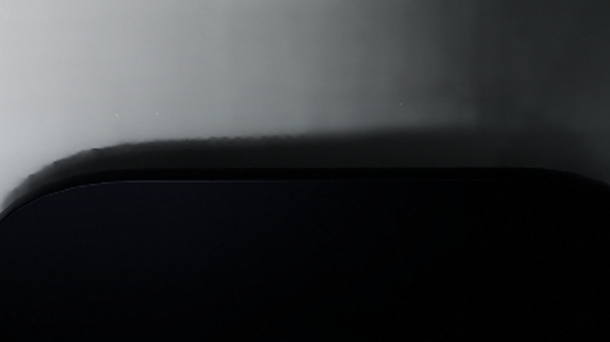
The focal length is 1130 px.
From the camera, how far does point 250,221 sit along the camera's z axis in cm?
7.9

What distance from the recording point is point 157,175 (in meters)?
0.08

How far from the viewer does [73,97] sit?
0.08m

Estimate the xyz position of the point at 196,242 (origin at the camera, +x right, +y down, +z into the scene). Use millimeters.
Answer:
(-8, 5, 80)

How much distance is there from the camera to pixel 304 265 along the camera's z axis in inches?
3.21

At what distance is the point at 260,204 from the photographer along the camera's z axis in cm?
7.8

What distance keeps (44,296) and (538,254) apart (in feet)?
0.12

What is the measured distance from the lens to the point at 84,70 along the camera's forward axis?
76 mm

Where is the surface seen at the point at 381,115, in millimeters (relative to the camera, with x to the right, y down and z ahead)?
(5, -4, 81)

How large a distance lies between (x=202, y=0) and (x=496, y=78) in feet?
0.07

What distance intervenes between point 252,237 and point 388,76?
1.5 centimetres

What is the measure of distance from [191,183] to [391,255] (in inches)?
0.61

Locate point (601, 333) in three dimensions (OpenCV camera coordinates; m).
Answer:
(0.022, 0.012, 0.087)

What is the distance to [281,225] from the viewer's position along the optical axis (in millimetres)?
79

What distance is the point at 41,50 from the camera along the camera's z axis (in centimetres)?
7.5

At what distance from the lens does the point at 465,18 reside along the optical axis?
7.7 centimetres
